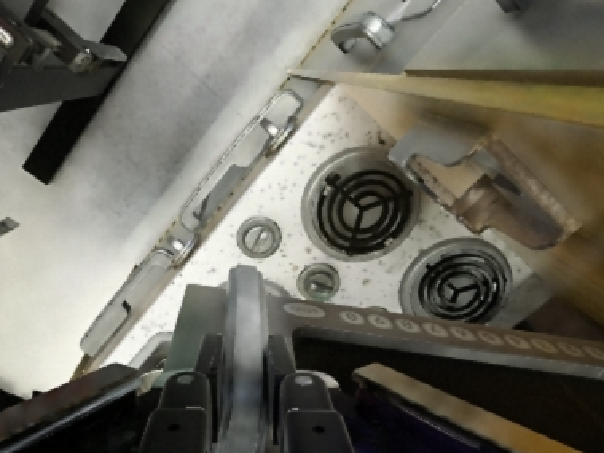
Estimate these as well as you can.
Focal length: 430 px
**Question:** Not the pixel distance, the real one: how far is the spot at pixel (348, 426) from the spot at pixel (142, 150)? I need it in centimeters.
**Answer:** I'd say 100.7 centimeters.

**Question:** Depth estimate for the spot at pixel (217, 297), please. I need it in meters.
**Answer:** Its depth is about 0.237 meters.

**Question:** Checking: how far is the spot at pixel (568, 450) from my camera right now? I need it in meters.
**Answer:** That's 0.081 meters.

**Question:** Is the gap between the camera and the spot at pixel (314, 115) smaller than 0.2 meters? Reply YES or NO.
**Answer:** NO

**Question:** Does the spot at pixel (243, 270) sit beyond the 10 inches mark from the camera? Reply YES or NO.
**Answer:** NO

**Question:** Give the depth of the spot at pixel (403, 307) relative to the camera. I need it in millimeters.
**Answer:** 555 millimeters.

